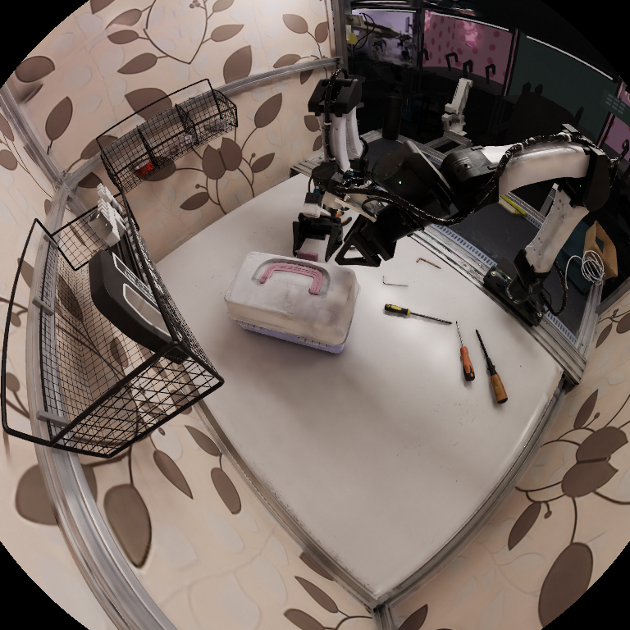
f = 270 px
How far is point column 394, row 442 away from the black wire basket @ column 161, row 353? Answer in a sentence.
It's about 46.7 cm.

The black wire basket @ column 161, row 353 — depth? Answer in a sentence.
It's 15.2 cm away.

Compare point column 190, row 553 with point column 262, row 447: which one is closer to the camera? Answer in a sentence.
The closer one is point column 190, row 553.

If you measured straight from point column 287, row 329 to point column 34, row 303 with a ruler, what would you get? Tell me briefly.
Roughly 42.9 cm in a straight line.

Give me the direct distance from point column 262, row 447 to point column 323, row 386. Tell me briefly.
About 18.0 cm apart.

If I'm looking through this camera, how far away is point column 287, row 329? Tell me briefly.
Looks like 51.9 cm.

